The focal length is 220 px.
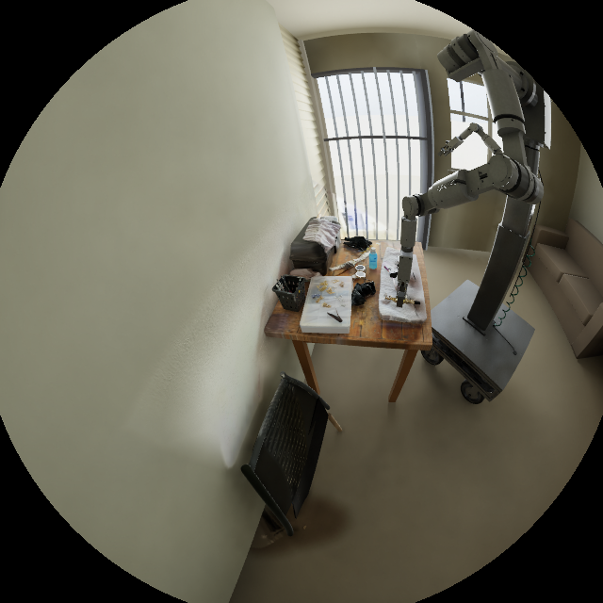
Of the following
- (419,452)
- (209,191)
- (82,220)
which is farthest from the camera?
(419,452)

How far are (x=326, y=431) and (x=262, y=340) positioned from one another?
73.3 cm

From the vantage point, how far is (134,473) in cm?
27.5

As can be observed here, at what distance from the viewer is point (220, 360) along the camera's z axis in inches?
24.02

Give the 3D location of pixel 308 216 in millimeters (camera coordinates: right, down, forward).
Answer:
(46, -555, 1372)

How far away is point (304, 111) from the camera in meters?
1.414

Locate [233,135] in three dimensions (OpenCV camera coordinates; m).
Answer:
(-0.224, -0.545, 0.561)

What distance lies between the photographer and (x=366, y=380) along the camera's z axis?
1.336 meters

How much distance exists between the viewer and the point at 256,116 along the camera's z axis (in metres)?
0.664

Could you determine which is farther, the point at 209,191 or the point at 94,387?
the point at 209,191

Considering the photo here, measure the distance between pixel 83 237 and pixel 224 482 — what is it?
0.814 meters

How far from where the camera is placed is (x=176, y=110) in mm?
333

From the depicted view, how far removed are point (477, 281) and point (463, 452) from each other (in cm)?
166.0

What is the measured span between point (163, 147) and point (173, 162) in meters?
0.048

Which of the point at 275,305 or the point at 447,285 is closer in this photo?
the point at 275,305

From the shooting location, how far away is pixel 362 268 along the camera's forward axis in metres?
1.022

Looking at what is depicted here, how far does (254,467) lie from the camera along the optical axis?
1.851 feet

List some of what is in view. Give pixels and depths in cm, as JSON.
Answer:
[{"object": "white rags", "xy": [320, 234], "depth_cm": 98.1}, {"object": "clear organiser box", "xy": [312, 317], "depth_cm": 80.8}, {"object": "black glove", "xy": [355, 297], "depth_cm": 86.1}, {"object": "black chair", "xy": [279, 434], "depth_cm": 68.7}, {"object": "black toolbox", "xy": [303, 256], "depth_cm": 100.4}, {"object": "black basket", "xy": [297, 301], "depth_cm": 86.8}]
